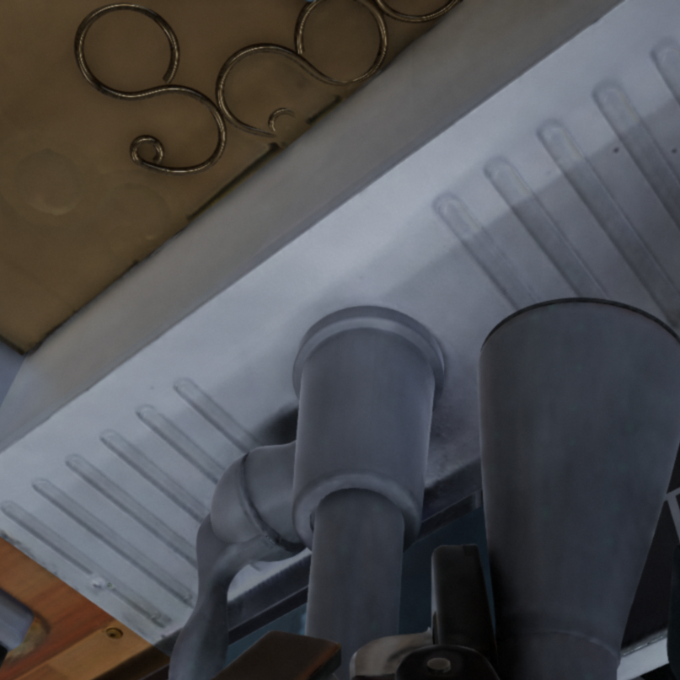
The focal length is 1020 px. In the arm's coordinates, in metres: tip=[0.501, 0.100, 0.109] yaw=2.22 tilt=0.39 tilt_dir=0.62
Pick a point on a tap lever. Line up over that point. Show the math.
Tap lever: at (206, 655)
Spot straight below the gripper: (549, 454)
Gap right in the image ≈ -0.083 m
Gap up in the image ≈ -0.094 m
Image right, in the arm's axes = (cos(yaw), sin(yaw)) = (cos(2.22), sin(2.22)) = (-0.605, 0.797)
Image up, in the arm's axes = (-sin(yaw), cos(yaw)) = (-0.797, -0.605)
Move = gap right × image right + gap up × image up = -0.083 × (-0.605, 0.797) + (-0.094) × (-0.797, -0.605) = (0.125, -0.009) m
Goal = tip + move = (0.501, 0.100) + (0.125, -0.009) = (0.626, 0.091) m
Distance to move = √(0.125² + (-0.009)²) = 0.125 m
Lined up already (within 0.02 m)? 0.125 ≥ 0.02, so no
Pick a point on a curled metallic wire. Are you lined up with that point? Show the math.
Curled metallic wire: at (296, 58)
Spot straight below the gripper: (549, 454)
Gap right in the image ≈ -0.068 m
Gap up in the image ≈ 0.001 m
Image right, in the arm's axes = (cos(yaw), sin(yaw)) = (cos(2.22), sin(2.22)) = (-0.605, 0.797)
Image up, in the arm's axes = (-sin(yaw), cos(yaw)) = (-0.797, -0.605)
Move = gap right × image right + gap up × image up = -0.068 × (-0.605, 0.797) + 0.001 × (-0.797, -0.605) = (0.040, -0.055) m
Goal = tip + move = (0.501, 0.100) + (0.040, -0.055) = (0.541, 0.045) m
Distance to move = √(0.040² + (-0.055)²) = 0.068 m
Lined up (within 0.02 m)? 0.068 ≥ 0.02, so no
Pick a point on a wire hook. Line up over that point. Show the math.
Wire hook: at (398, 15)
Spot straight below the gripper: (549, 454)
Gap right in the image ≈ -0.030 m
Gap up in the image ≈ 0.014 m
Image right, in the arm's axes = (cos(yaw), sin(yaw)) = (cos(2.22), sin(2.22)) = (-0.605, 0.797)
Image up, in the arm's axes = (-sin(yaw), cos(yaw)) = (-0.797, -0.605)
Move = gap right × image right + gap up × image up = -0.030 × (-0.605, 0.797) + 0.014 × (-0.797, -0.605) = (0.007, -0.032) m
Goal = tip + move = (0.501, 0.100) + (0.007, -0.032) = (0.508, 0.068) m
Distance to move = √(0.007² + (-0.032)²) = 0.033 m
Lined up already (within 0.02 m)? 0.033 ≥ 0.02, so no
